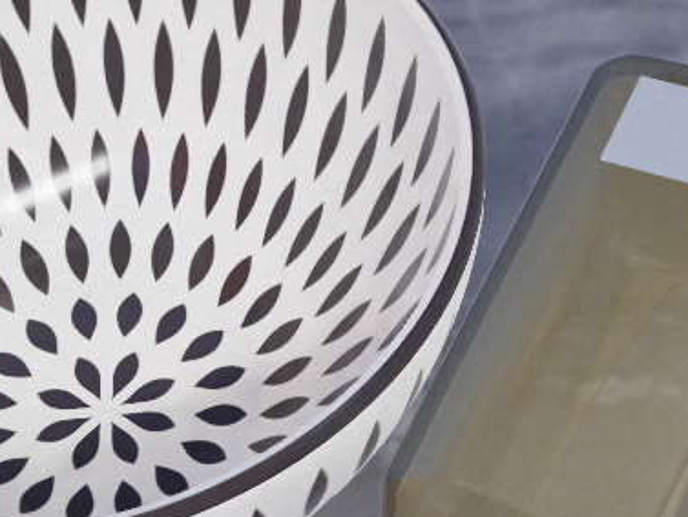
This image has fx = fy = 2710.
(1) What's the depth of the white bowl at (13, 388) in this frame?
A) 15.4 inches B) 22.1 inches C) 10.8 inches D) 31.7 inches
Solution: A)
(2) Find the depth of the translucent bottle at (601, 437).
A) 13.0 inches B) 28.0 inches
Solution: A)
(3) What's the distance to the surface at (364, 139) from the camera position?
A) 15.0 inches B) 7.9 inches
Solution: A)
